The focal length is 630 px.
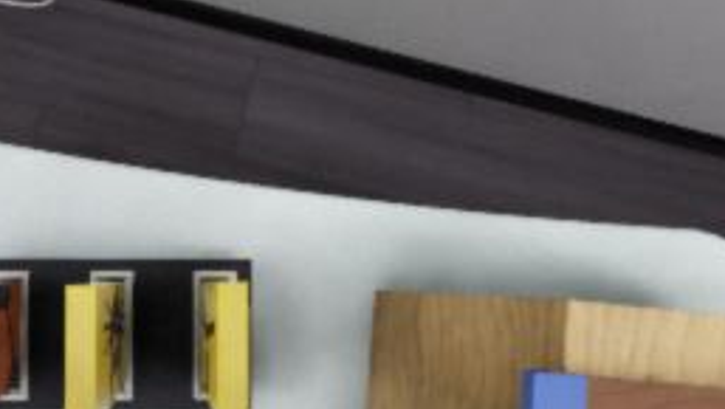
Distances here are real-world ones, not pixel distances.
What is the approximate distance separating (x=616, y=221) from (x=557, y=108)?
19.0cm

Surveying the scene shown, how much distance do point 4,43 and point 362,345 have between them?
81.9 centimetres

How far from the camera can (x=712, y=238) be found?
291mm

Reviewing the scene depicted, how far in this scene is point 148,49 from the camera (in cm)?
87.6

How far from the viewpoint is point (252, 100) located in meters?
0.914

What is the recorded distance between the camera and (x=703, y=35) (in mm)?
790

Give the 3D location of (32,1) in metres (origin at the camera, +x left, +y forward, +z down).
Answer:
(0.480, 0.833, -0.297)

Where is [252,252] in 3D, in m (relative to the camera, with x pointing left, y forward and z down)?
(0.044, 0.235, 0.019)

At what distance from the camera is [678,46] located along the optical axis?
2.692ft

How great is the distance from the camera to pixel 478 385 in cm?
16.4

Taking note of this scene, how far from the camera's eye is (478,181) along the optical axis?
3.283ft

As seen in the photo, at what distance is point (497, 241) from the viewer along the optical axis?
10.42 inches

